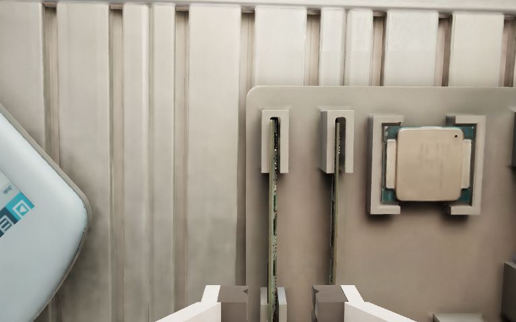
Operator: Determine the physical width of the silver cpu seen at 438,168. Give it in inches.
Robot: 2.0 inches
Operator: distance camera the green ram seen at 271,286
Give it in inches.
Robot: 9.5 inches
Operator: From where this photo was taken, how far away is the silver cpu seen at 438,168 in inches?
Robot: 9.9 inches
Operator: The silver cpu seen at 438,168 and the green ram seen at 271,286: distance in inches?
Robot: 4.6 inches
